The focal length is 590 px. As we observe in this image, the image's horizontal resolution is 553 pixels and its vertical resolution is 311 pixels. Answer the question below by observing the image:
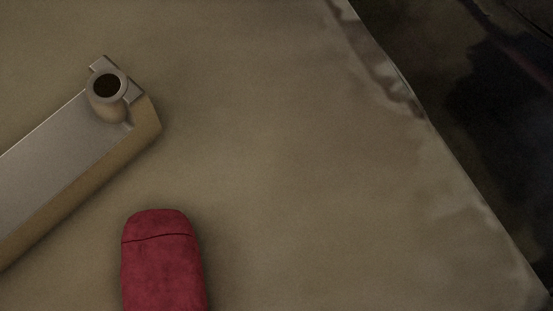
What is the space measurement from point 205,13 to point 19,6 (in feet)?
0.271

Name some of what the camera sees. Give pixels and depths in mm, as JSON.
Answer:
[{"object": "lever handle", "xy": [66, 160], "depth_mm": 212}]

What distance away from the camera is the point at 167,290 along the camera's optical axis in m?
0.195

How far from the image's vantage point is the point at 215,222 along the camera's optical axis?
223mm

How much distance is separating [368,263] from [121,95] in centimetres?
10.7

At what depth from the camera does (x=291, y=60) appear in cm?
25.0

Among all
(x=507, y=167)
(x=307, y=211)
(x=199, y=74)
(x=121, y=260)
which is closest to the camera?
(x=121, y=260)

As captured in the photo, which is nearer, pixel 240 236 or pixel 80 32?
pixel 240 236

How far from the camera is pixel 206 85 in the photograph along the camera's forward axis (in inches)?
9.67

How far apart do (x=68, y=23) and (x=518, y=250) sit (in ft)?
0.676

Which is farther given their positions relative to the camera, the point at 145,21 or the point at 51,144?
the point at 145,21

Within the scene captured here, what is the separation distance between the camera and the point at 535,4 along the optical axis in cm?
49.8

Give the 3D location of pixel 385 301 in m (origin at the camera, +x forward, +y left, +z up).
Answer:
(0.211, -0.039, -0.052)

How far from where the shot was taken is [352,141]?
0.773 ft

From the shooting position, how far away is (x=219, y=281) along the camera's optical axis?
0.703 ft

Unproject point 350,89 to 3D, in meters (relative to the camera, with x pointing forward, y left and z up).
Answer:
(0.245, -0.030, 0.027)

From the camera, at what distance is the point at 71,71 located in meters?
0.248

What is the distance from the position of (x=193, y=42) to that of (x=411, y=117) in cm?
9.7
